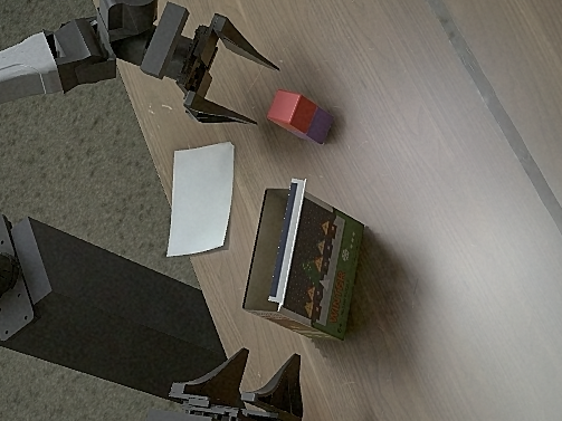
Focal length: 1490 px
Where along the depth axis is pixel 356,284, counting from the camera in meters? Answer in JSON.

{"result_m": 1.88}

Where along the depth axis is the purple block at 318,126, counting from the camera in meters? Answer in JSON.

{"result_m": 1.96}

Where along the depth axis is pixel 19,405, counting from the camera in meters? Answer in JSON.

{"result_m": 3.34}

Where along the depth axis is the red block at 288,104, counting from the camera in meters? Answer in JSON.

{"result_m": 1.92}

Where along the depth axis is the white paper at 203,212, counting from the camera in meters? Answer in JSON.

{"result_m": 2.06}

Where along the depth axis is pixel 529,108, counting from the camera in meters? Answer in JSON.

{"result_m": 1.82}

